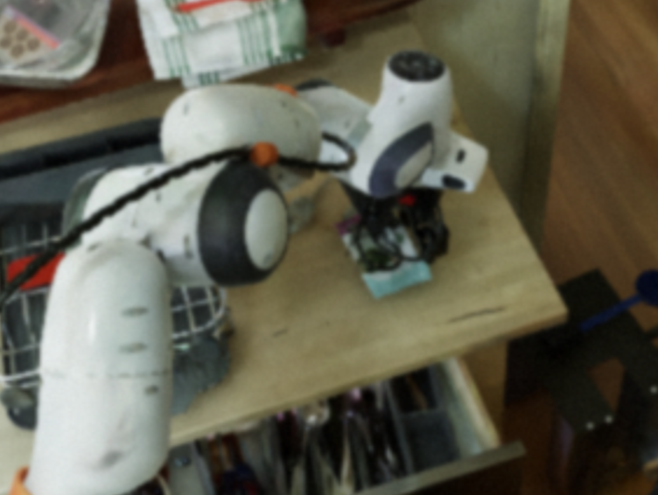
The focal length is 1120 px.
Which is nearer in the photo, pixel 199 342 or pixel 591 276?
pixel 199 342

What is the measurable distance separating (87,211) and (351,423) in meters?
0.741

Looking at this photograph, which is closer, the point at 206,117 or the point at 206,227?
the point at 206,227

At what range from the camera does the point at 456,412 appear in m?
1.660

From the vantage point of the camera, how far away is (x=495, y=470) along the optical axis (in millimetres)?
1452

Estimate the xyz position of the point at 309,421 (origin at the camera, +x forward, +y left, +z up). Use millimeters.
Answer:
(1645, 29, -253)

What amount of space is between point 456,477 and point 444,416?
196 millimetres

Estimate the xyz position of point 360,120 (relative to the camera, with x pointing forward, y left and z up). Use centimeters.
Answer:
(130.9, -3.7, 14.8)

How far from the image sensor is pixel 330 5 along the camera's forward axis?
169.2 centimetres

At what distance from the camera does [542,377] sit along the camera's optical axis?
2148 millimetres

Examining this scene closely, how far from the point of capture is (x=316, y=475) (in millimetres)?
1599

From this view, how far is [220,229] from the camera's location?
93.0 cm

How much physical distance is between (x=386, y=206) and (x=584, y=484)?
110.3cm

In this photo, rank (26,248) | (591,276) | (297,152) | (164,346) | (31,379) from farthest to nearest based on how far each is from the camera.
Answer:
(591,276), (26,248), (31,379), (297,152), (164,346)

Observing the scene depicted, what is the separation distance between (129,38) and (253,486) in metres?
0.689

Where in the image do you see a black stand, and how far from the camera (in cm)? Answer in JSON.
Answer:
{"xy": [584, 449], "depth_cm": 214.4}

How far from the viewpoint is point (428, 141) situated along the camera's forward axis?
1318 millimetres

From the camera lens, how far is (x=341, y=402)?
5.489 feet
